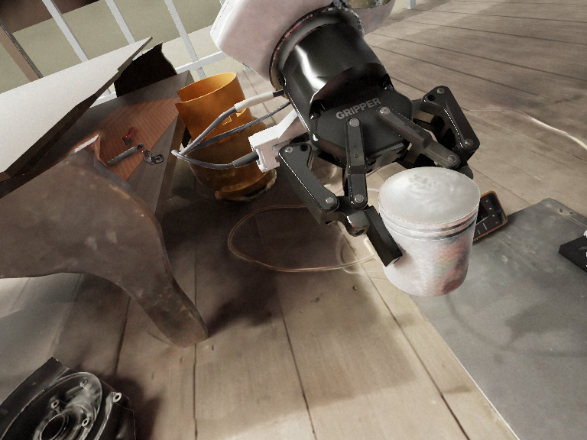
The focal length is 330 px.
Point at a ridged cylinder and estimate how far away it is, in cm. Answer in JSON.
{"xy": [443, 196], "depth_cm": 19.1}
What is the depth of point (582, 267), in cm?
51.4
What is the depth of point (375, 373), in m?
0.492
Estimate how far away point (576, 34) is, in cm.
118.5
